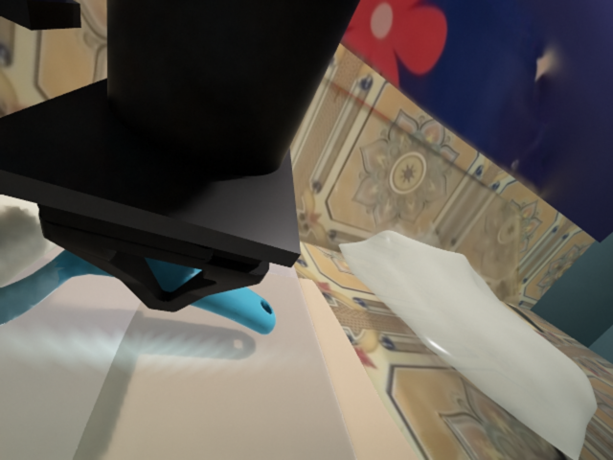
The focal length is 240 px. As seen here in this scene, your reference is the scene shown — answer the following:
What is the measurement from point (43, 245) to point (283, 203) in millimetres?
144

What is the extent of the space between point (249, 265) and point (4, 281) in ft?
0.388

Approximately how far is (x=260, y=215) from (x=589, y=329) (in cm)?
183.5

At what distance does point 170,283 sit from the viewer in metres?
0.127

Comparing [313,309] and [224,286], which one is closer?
[224,286]

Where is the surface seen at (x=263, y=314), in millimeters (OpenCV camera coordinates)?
(-28, 56, 156)

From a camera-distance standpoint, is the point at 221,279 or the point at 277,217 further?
the point at 221,279

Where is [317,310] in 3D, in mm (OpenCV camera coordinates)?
(12, 84, 250)

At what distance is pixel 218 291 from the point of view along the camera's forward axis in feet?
0.349

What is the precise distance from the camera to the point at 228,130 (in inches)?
2.41

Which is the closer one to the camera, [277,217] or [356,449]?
[277,217]

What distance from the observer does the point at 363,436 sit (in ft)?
0.491

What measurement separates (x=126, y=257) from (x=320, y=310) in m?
0.196

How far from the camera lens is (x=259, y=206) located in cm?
6.6

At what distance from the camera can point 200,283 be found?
10.6cm

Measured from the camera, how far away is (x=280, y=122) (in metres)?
0.067

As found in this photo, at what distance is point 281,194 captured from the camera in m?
0.077
